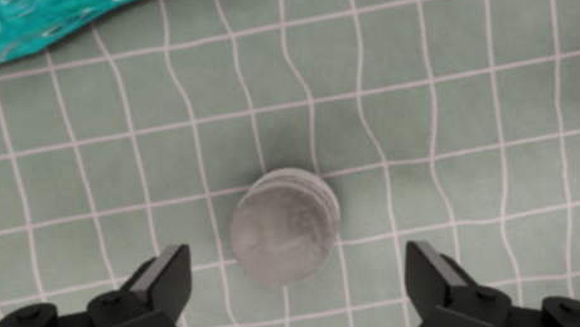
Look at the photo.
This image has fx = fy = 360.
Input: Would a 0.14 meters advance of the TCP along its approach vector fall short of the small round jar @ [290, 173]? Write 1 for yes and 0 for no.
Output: 0
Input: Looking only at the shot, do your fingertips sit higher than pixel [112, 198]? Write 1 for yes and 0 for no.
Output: 0.
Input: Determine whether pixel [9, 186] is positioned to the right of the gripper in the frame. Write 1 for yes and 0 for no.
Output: 0
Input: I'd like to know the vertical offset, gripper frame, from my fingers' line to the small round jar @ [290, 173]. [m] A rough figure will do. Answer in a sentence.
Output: It's 0.02 meters up.
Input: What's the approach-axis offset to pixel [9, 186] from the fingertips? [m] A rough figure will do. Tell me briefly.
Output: 0.10 meters or so.
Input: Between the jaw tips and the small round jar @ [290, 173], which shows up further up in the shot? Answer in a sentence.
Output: In the shot, the small round jar @ [290, 173] appears further up.
